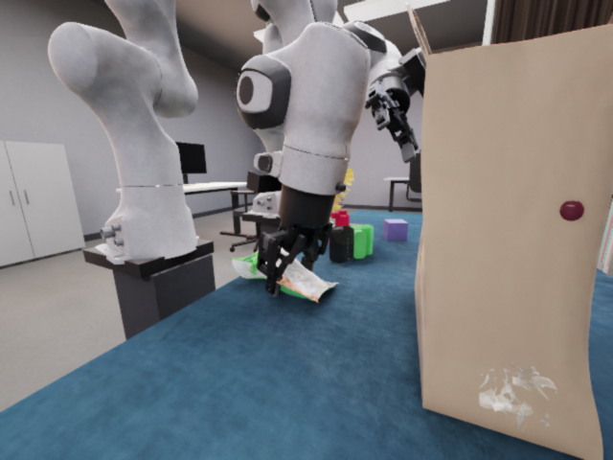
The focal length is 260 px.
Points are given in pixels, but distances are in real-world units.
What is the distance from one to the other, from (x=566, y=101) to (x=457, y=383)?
199 millimetres

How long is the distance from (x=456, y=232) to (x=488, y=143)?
61 millimetres

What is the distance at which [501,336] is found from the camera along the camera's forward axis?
179 millimetres

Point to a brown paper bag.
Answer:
[499,170]

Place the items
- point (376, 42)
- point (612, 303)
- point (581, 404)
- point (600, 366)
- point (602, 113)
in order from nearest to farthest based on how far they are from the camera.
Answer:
point (602, 113) → point (581, 404) → point (600, 366) → point (612, 303) → point (376, 42)

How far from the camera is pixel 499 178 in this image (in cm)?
16.9

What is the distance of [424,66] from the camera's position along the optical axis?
494mm

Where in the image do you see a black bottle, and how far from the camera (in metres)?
(337,233), 0.506 metres

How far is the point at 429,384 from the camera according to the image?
0.664 feet

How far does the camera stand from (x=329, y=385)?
0.229m

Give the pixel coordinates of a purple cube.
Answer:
[391,229]

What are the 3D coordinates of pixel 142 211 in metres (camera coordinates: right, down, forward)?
(-0.308, -0.035, 0.486)

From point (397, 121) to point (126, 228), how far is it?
53.9cm

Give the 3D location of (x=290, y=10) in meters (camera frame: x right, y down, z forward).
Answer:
(-0.024, -0.330, 0.389)

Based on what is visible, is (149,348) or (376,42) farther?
(376,42)

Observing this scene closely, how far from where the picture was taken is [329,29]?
0.854 feet

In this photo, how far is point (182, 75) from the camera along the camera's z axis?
0.511m

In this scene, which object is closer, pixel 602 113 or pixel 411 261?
pixel 602 113

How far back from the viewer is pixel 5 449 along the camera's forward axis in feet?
0.589
